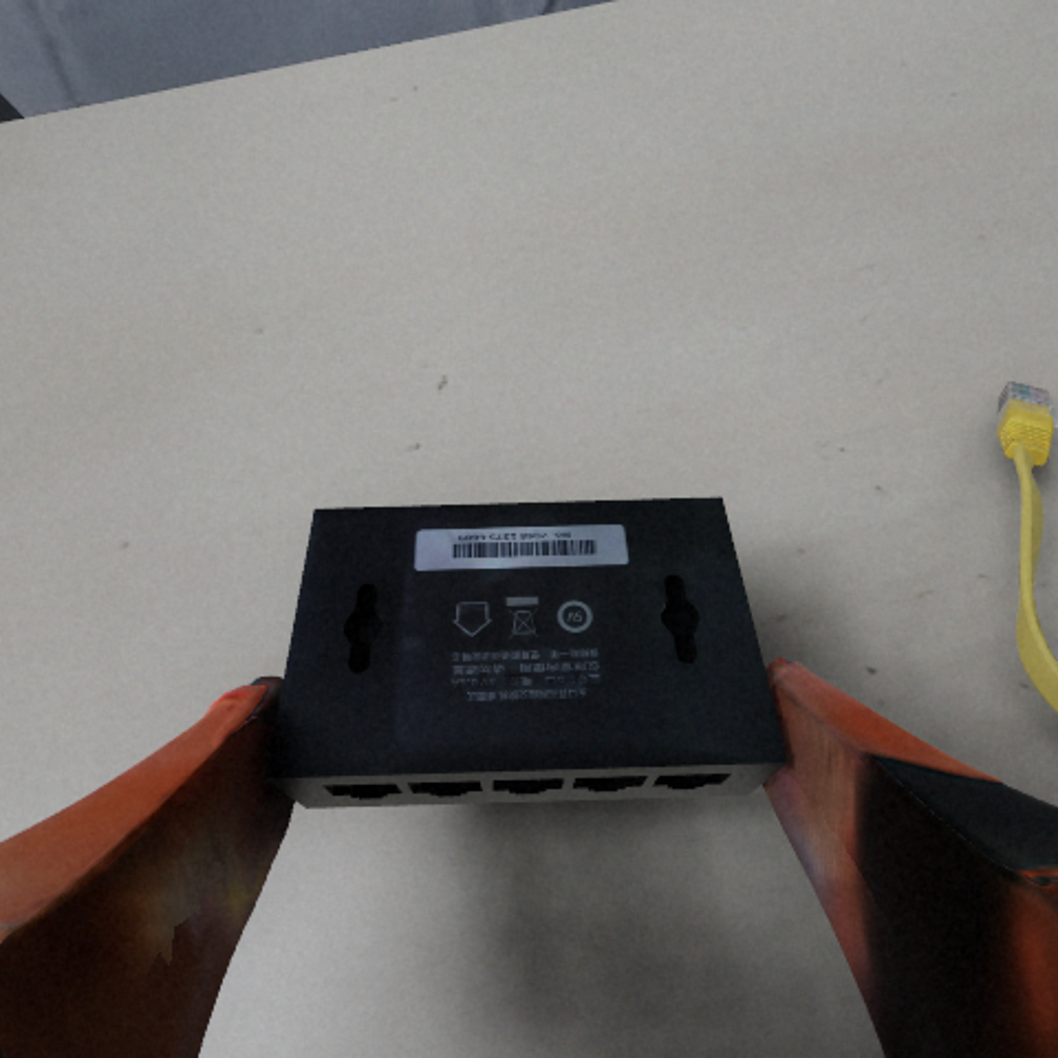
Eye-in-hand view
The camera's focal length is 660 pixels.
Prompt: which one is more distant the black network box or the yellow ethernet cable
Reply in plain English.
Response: The yellow ethernet cable is more distant.

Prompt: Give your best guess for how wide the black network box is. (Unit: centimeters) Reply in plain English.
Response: 5.5 cm or so.

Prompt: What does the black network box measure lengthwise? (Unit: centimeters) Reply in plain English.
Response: Roughly 8.2 cm.

